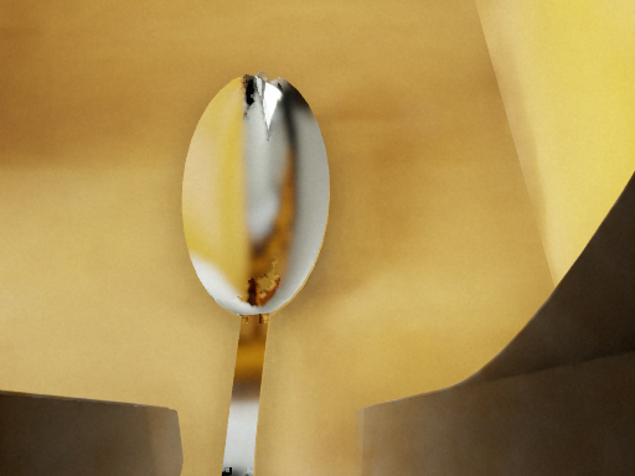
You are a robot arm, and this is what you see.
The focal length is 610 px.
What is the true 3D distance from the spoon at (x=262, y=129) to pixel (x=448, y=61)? 2.6 in
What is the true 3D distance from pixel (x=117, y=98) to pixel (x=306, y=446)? 4.4 in
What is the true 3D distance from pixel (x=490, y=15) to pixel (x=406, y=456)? 6.5 in
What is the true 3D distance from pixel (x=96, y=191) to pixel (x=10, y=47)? 2.6 in
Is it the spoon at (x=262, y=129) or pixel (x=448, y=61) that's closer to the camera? the spoon at (x=262, y=129)
